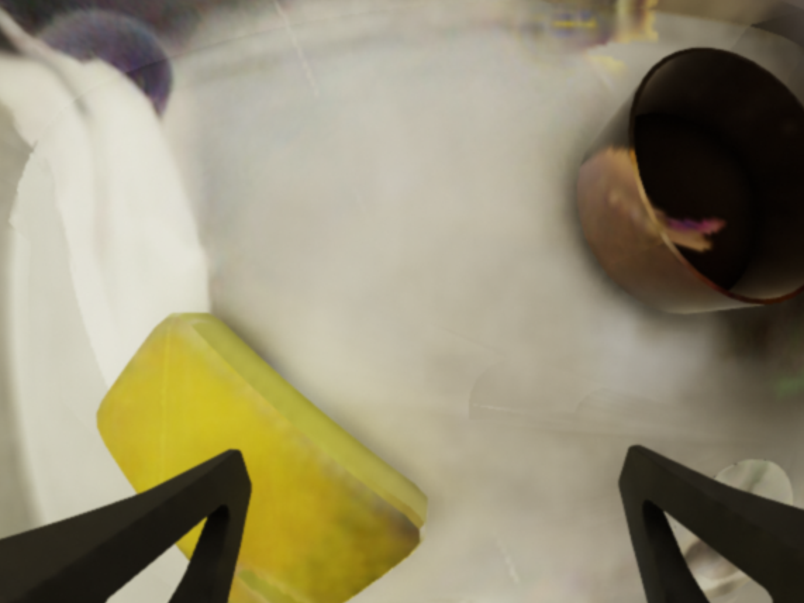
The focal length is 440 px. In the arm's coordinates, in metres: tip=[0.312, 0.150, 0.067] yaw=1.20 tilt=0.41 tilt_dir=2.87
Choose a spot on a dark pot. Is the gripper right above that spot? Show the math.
Dark pot: at (692, 186)
Where the gripper would land: (439, 435)
Error right in the image ≈ 0.092 m
Error up in the image ≈ 0.083 m
Image right, in the arm's axes = (cos(yaw), sin(yaw)) = (cos(1.20), sin(1.20)) = (0.362, 0.932)
Image up, in the arm's axes = (-sin(yaw), cos(yaw)) = (-0.932, 0.362)
Move = error right × image right + error up × image up = 0.092 × (0.362, 0.932) + 0.083 × (-0.932, 0.362) = (-0.044, 0.116) m
Goal = tip + move = (0.312, 0.150) + (-0.044, 0.116) = (0.268, 0.266) m
Length of the move = √((-0.044)² + 0.116²) = 0.124 m
Lined up (within 0.02 m)? 0.124 ≥ 0.02, so no
